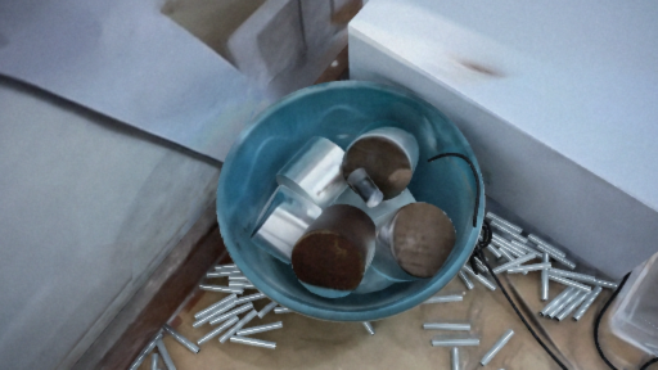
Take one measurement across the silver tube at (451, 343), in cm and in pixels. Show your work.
Actual span: about 3.1 cm
Edges: (431, 343), (479, 343)
Span in the image = 479 - 431 = 48 px
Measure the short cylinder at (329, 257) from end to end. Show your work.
Actual span: about 6.1 cm
Edges: (313, 292), (355, 207)
Span in the image = sqrt((355 - 313)^2 + (292 - 207)^2) = 95 px
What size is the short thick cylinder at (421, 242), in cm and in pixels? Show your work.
Actual span: about 4.9 cm
Edges: (375, 242), (454, 242)
Span in the image = 454 - 375 = 79 px
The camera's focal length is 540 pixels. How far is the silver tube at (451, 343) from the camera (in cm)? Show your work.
Depth = focal length * actual span / span in the image = 540 * 3.1 / 48 = 34.9 cm
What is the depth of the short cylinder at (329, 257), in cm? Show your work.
Depth = focal length * actual span / span in the image = 540 * 6.1 / 95 = 34.7 cm
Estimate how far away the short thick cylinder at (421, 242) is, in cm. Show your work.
Depth = focal length * actual span / span in the image = 540 * 4.9 / 79 = 33.5 cm
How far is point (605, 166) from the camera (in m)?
0.310
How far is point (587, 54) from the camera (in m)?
0.347
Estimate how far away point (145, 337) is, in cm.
35.6
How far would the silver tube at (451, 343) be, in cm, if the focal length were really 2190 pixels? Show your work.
Depth = focal length * actual span / span in the image = 2190 * 3.1 / 48 = 141.4 cm
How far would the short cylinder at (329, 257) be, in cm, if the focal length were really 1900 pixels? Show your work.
Depth = focal length * actual span / span in the image = 1900 * 6.1 / 95 = 122.0 cm
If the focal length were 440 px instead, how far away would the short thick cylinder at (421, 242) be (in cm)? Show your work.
Depth = focal length * actual span / span in the image = 440 * 4.9 / 79 = 27.3 cm
